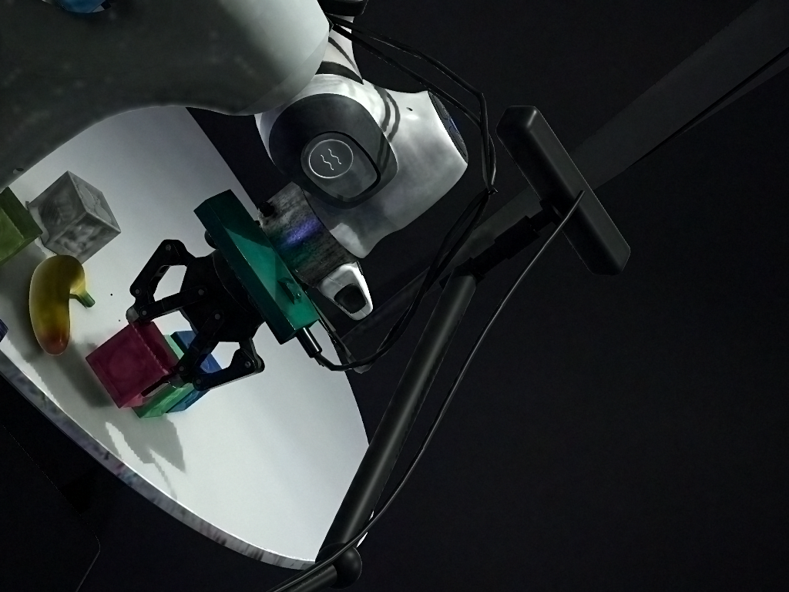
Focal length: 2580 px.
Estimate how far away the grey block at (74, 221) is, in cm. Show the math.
Physical size ≈ 7.5 cm
Endpoints: (47, 188), (98, 250)
Apparent size = √((98 − 47)² + (250 − 188)²) = 80 px
Depth = focal length × physical size ÷ apparent size = 2580 × 7.5 ÷ 80 = 241.9 cm
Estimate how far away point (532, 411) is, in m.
3.237
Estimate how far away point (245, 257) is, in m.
2.112
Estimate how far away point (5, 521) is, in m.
1.898
